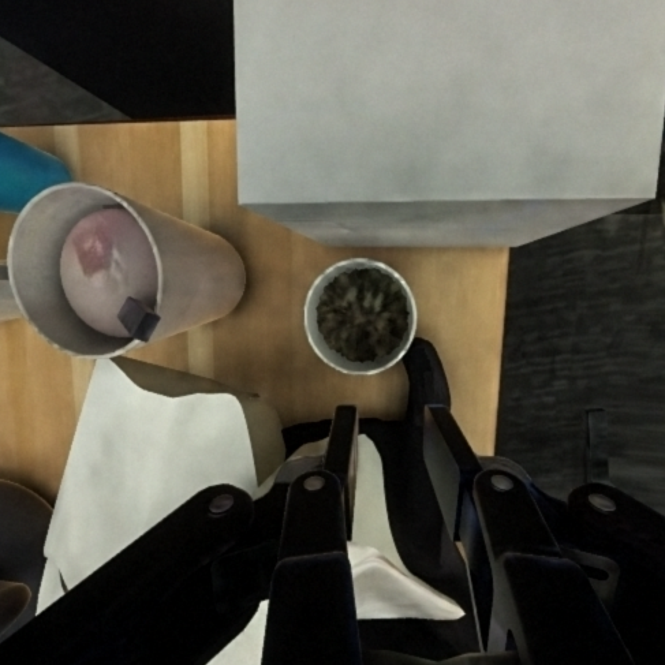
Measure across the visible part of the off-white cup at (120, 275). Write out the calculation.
Real size ≈ 9.7 cm
Opposite edges: (86, 358), (150, 207)
Apparent size = √((150 - 86)² + (358 - 207)²) = 164 px
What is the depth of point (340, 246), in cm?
28.4
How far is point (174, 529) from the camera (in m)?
0.060
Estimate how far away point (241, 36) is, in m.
0.127
